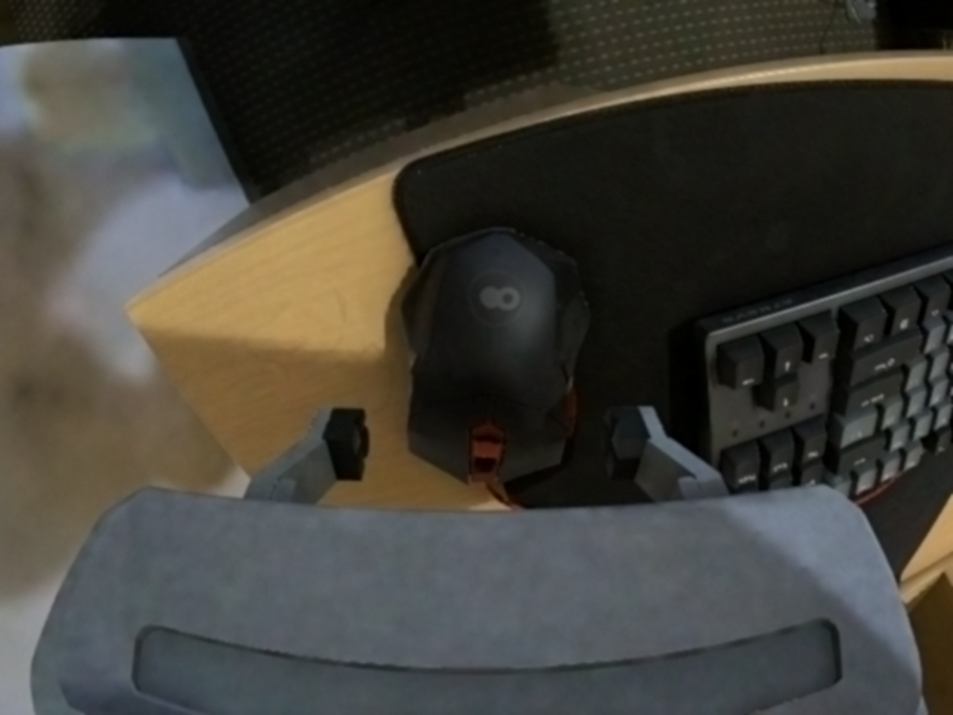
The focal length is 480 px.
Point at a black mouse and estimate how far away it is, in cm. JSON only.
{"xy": [508, 353], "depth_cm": 15.2}
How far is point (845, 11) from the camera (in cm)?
63.2
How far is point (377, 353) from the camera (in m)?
0.200
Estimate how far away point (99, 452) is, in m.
0.421
